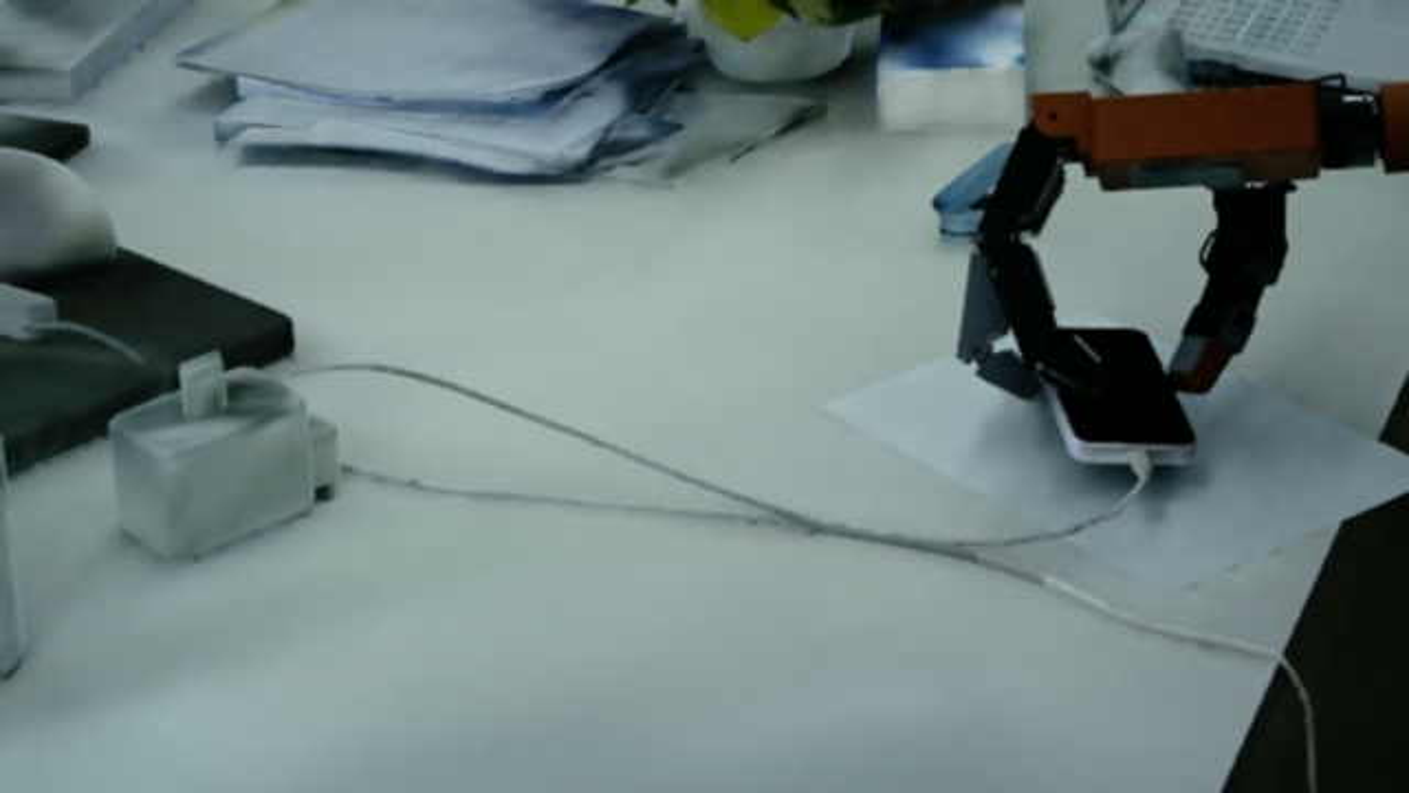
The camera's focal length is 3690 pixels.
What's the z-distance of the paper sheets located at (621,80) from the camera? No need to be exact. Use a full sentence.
From where the picture was taken, the paper sheets located at (621,80) is about 2.6 meters away.
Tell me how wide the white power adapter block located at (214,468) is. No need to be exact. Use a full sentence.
A grasp on the white power adapter block located at (214,468) requires a jaw opening of about 0.1 meters.
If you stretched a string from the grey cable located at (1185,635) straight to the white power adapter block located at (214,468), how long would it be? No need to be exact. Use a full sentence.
A string stretched from the grey cable located at (1185,635) to the white power adapter block located at (214,468) would measure 0.5 meters.
